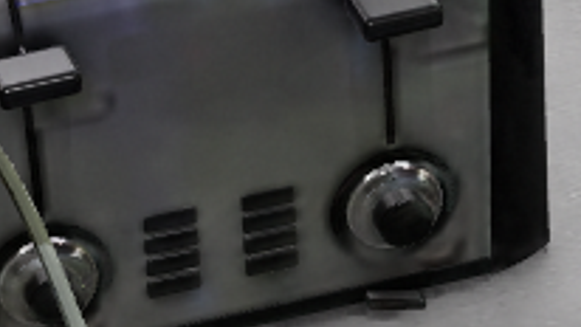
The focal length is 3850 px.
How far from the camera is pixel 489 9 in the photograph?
1461 mm

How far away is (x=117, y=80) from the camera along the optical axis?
1423mm

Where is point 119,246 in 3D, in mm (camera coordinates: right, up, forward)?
(-65, -32, 1462)

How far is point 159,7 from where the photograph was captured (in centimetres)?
141.3

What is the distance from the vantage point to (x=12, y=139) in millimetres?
1421

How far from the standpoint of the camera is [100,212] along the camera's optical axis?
4.759 feet

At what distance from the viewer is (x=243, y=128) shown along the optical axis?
1452 millimetres

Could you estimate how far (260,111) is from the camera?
1.451m

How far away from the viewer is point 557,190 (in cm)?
158.3

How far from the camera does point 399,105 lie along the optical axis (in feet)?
4.824
